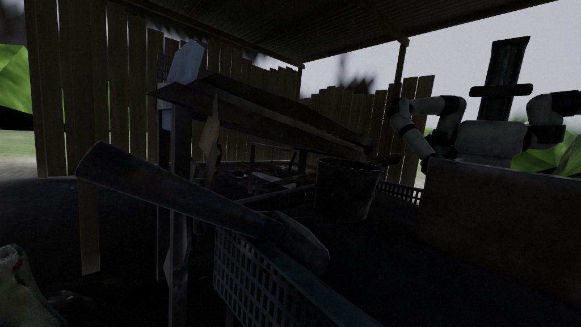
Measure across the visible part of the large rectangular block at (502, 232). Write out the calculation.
Physical span ≈ 24.5 cm
Opposite edges: (497, 273), (512, 169)
Span in pixels = sqrt((512 - 497)^2 + (273 - 169)^2) = 105 px
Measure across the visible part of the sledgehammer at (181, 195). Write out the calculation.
Physical span ≈ 34.4 cm
Opposite edges: (84, 155), (329, 256)
Span in pixels = sqrt((329 - 84)^2 + (256 - 155)^2) = 265 px
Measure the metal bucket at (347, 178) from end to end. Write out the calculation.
Physical span ≈ 17.6 cm
Opposite edges: (315, 186), (374, 194)
Span in pixels = sqrt((374 - 315)^2 + (194 - 186)^2) = 60 px
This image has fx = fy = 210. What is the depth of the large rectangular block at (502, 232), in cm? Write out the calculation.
Distance from the camera = focal length * physical span / span in pixels = 210 * 24.5 / 105 = 49.0 cm
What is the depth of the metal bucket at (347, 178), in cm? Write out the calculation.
Distance from the camera = focal length * physical span / span in pixels = 210 * 17.6 / 60 = 61.6 cm
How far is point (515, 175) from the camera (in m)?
0.464
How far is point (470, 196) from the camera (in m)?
0.521
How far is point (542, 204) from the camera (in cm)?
44.0
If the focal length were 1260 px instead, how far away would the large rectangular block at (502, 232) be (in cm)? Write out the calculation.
Distance from the camera = focal length * physical span / span in pixels = 1260 * 24.5 / 105 = 294.0 cm
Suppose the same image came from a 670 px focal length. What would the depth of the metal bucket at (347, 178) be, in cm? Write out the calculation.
Distance from the camera = focal length * physical span / span in pixels = 670 * 17.6 / 60 = 196.5 cm
